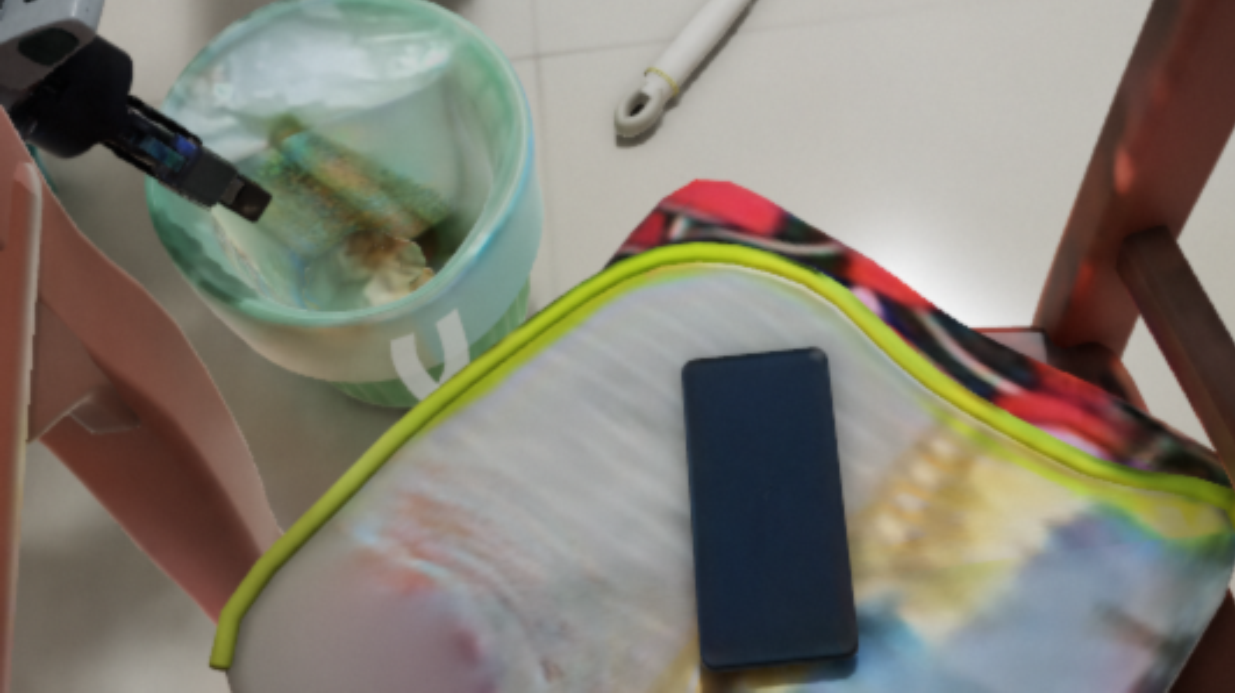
Based on the photo, the length of the black phone at (791, 617) is estimated at 6.1 inches.
To grasp the black phone at (791, 617), the gripper must open about 2.8 inches.
The z-distance from the camera to the black phone at (791, 617) is 33.6 inches.
